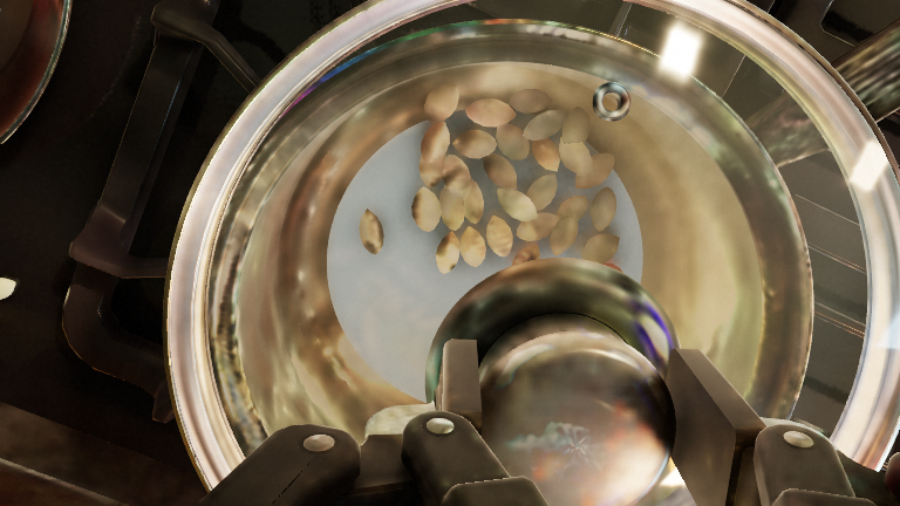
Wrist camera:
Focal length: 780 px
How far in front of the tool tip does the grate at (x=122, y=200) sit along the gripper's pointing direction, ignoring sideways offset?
17.9 centimeters
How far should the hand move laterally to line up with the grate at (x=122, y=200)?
16.4 centimeters to the left
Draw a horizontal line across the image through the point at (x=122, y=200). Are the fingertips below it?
yes
